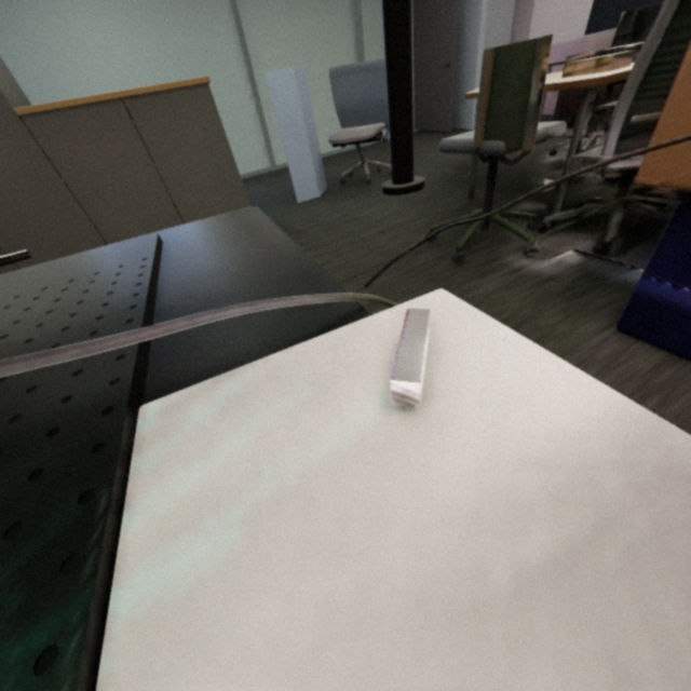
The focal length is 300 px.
Query: The short bar located at (401, 387) from the spot at (654, 612), distance (m)?
Result: 0.091
Query: Between the short bar located at (401, 387) and the spot at (617, 384), which is further from where the shot was taken?
Result: spot at (617, 384)
Query: quick check: the green swivel chair located at (504, 124) or the spot at (682, 539) closer to cam?
Result: spot at (682, 539)
Query: How far does the spot at (195, 392) lie from the point of view of this shot (m)?
Result: 0.166
Query: How much further away from here is the spot at (2, 416) than the spot at (654, 612) (m)?
Result: 0.092
